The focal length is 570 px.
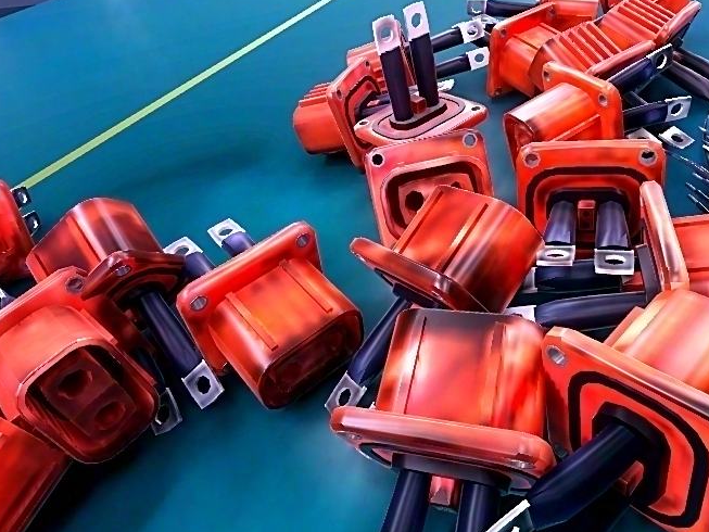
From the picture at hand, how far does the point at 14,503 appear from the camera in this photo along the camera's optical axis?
0.130m

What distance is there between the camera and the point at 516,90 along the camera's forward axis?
0.905 ft

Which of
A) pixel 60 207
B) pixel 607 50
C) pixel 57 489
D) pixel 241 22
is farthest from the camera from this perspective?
pixel 241 22

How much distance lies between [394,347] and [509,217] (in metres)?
0.041

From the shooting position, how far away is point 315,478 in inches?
5.33

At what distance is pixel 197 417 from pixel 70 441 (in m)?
0.030

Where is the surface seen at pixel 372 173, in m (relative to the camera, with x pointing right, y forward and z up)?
(0.007, 0.184, 0.030)

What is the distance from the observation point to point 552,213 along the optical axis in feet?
0.493

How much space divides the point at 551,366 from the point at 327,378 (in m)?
0.071

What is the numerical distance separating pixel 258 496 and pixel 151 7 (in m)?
0.664

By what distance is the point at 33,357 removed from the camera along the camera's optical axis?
0.131m

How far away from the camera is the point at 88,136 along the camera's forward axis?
358 millimetres

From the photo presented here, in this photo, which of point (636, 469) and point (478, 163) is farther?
point (478, 163)

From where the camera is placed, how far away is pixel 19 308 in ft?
0.474

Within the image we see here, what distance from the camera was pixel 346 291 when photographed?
0.608 feet

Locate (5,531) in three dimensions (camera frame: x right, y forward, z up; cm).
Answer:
(-7.2, 12.8, -5.5)

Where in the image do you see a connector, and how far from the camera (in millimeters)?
(693,365), 91 millimeters

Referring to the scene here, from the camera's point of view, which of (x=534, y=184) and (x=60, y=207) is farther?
(x=60, y=207)
